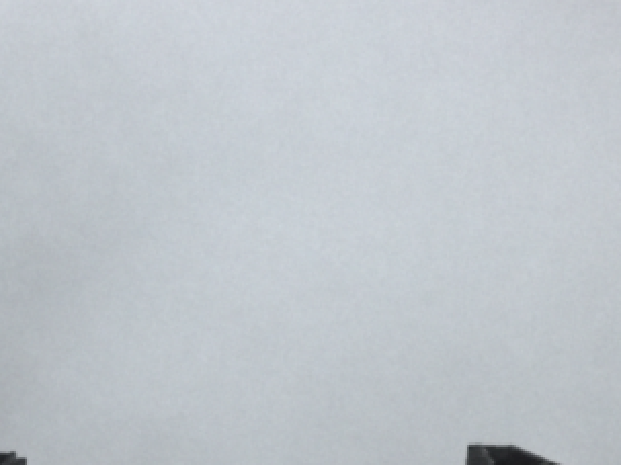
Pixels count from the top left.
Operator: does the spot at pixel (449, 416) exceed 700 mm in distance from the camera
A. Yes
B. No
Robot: B
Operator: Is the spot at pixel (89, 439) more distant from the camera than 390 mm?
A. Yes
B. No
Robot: A
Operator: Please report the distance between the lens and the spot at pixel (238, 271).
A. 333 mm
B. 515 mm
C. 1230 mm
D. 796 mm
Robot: B
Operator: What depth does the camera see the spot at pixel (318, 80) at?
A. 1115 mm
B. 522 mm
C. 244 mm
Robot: B
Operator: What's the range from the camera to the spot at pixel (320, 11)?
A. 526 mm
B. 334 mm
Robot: A
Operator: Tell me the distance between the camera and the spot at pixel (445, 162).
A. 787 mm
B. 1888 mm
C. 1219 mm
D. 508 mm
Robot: D
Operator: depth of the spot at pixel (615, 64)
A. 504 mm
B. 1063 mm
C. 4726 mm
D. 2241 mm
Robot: A
